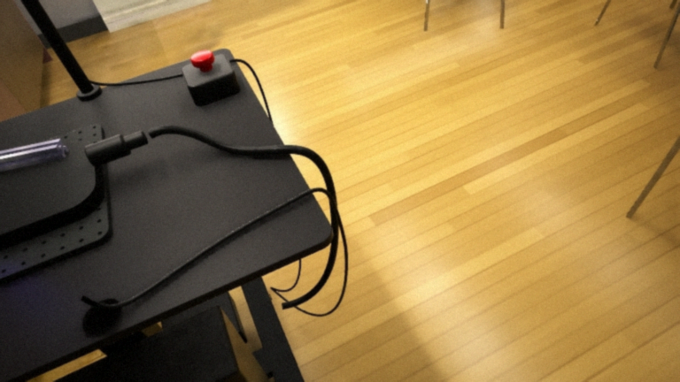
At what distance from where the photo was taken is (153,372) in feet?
2.58

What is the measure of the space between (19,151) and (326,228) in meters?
0.51

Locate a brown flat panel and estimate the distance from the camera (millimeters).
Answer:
[3, 31], 2281 millimeters

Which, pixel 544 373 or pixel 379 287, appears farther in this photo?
pixel 379 287

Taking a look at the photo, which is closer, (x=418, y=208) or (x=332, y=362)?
(x=332, y=362)

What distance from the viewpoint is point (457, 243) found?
4.881 ft

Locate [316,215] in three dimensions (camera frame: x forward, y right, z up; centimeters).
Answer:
(59.0, -3.2, -3.3)

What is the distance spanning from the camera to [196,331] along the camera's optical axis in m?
0.83

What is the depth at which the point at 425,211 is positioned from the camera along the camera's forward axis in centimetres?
160.3

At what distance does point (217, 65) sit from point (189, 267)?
0.43m

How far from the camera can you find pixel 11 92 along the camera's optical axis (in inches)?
80.48

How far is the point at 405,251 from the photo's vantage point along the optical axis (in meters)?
1.49

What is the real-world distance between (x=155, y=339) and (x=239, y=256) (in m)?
0.41

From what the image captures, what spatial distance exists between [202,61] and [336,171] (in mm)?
1071

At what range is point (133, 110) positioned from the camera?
2.742 feet

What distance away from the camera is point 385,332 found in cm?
130.3

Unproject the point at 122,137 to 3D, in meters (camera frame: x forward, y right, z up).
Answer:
(0.668, -0.334, 0.082)

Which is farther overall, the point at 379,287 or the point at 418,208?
the point at 418,208
